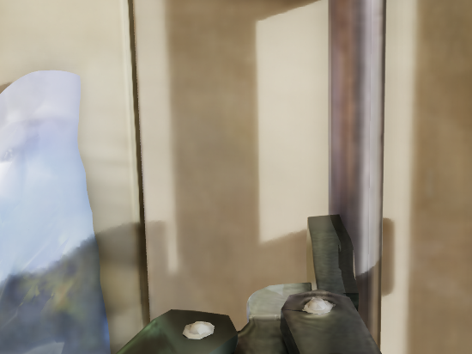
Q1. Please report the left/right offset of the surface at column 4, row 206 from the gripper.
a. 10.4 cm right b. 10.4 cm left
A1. b. 10.4 cm left

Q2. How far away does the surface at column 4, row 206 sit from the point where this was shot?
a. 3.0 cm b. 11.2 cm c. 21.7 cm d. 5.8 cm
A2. c. 21.7 cm

